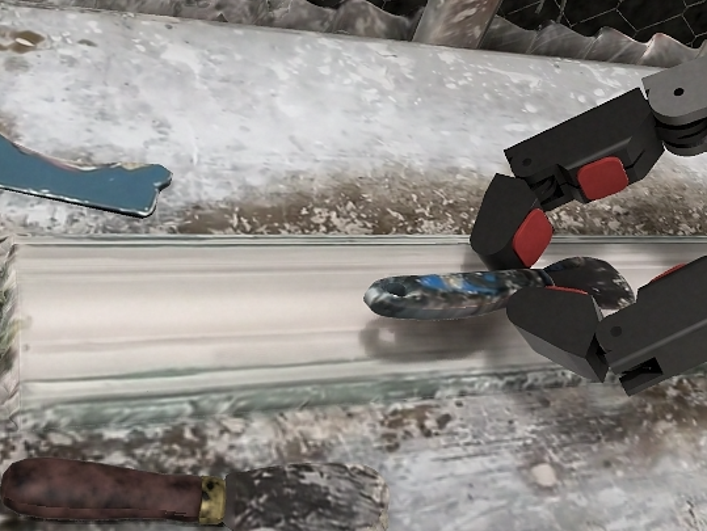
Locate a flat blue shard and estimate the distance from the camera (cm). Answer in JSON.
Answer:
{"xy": [1, 164], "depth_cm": 56.5}

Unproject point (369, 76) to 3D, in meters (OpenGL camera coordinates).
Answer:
(0.013, 0.160, -0.746)

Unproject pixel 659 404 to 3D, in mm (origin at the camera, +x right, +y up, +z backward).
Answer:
(212, -97, -609)

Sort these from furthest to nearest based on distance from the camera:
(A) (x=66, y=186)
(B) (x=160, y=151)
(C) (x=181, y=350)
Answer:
(B) (x=160, y=151) > (A) (x=66, y=186) > (C) (x=181, y=350)

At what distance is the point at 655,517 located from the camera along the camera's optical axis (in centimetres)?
54.8

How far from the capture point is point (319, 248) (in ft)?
1.878

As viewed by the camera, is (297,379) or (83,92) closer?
(297,379)

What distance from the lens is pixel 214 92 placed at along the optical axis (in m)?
0.673

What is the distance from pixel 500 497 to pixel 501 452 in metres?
0.030

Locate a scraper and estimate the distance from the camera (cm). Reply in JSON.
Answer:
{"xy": [327, 493], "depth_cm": 48.3}

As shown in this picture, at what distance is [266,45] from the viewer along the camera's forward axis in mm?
730

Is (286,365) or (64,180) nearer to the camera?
(286,365)

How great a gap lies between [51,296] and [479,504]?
0.267 metres

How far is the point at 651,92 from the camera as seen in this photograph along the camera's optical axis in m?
0.510

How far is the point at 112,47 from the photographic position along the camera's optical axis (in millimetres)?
670

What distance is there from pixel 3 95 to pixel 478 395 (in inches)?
14.78

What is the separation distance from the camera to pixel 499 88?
79.4cm

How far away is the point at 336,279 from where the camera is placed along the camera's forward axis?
1.816ft

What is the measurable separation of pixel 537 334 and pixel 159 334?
20.7 centimetres
